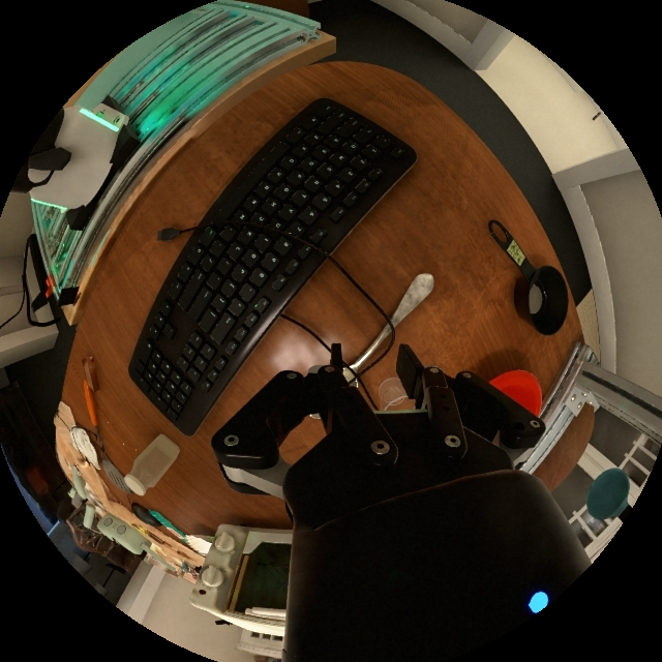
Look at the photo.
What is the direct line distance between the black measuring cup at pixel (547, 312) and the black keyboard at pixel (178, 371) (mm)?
Best guess: 485 mm.
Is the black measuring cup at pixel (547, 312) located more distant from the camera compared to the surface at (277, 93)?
Yes.
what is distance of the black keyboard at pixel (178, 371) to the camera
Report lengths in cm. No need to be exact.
The black keyboard at pixel (178, 371) sits about 25 cm away.
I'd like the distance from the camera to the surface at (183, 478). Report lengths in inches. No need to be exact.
Approximately 12 in.
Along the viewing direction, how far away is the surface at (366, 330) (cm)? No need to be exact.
25 cm, roughly.
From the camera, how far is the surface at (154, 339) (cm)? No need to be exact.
It's roughly 24 cm from the lens.
